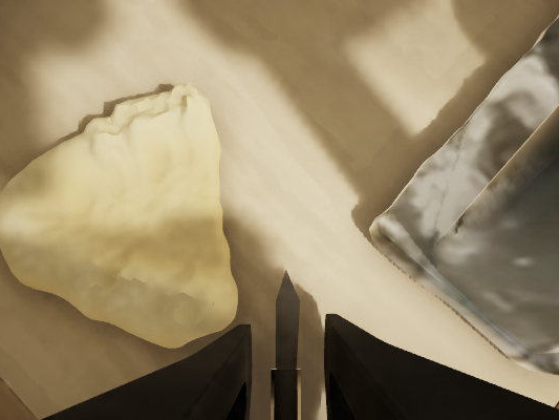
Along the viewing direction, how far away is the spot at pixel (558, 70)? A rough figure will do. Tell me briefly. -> 13 cm or so.
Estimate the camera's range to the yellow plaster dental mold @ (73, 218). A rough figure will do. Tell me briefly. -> 13 cm or so.
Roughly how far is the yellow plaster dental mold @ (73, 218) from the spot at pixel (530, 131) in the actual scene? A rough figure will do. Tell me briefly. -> 12 cm
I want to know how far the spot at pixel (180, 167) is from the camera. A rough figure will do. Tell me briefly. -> Around 13 cm.
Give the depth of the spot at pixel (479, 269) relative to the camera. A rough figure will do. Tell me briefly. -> Approximately 10 cm.
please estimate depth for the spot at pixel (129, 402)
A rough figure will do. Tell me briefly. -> 6 cm.
